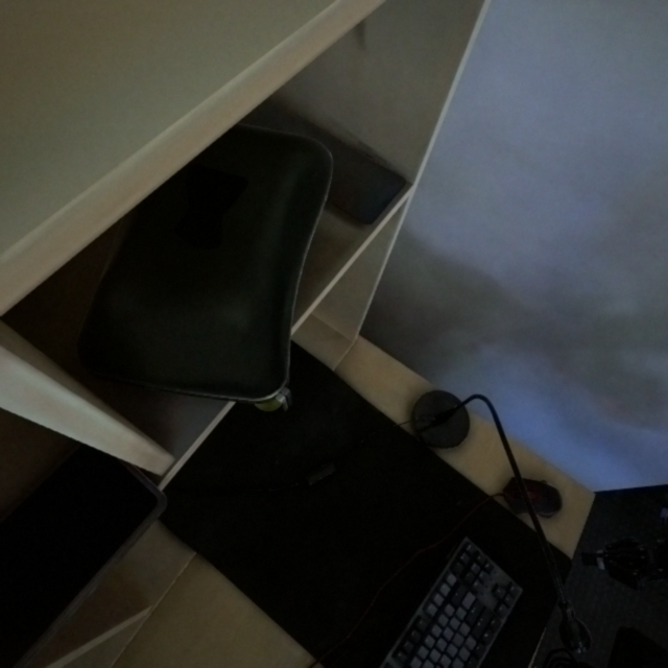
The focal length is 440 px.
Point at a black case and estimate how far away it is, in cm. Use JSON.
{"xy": [168, 281], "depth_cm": 28.1}
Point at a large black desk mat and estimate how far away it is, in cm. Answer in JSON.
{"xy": [318, 577], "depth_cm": 76.3}
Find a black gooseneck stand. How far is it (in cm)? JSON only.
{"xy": [456, 420], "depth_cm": 88.7}
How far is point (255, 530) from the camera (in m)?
0.780
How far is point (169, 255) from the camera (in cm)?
29.4
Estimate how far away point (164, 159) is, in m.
0.141
